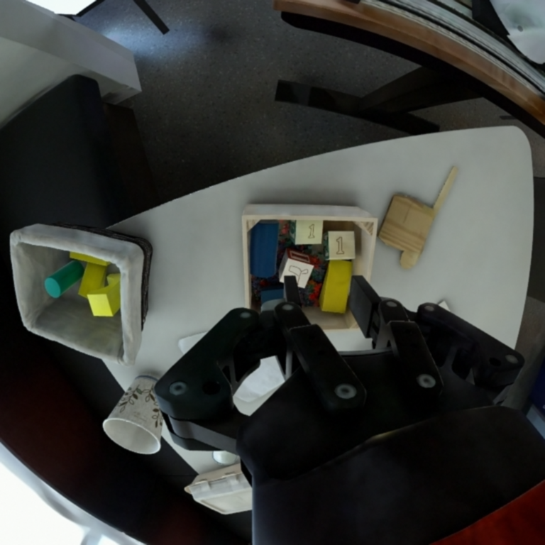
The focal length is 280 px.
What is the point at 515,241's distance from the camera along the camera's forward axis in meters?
0.335

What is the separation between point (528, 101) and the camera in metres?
0.235

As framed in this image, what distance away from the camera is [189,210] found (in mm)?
315

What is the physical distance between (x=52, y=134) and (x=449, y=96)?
864 millimetres

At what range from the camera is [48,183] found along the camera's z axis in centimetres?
51.3

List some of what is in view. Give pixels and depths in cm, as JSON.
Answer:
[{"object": "yellow block", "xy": [338, 296], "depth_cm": 33.1}, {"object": "green cylinder block", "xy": [53, 285], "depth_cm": 27.4}, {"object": "white block", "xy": [297, 265], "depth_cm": 30.1}, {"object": "paper cup", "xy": [138, 414], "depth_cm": 32.0}]

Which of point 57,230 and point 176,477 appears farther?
point 176,477

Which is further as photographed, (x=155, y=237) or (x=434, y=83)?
(x=434, y=83)

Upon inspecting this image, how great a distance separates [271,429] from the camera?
0.066 metres

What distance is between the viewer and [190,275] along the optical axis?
1.139 feet

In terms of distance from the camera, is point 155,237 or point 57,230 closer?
point 57,230

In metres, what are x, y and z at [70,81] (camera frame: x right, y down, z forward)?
(-0.464, -0.440, 0.426)

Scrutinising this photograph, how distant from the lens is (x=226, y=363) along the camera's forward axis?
9.7 cm

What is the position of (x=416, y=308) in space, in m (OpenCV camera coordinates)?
(0.210, 0.052, 0.375)

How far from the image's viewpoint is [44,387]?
0.643 metres

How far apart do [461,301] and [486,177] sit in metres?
0.193

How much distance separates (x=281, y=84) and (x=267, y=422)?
94.5 cm

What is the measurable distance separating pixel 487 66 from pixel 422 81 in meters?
0.204
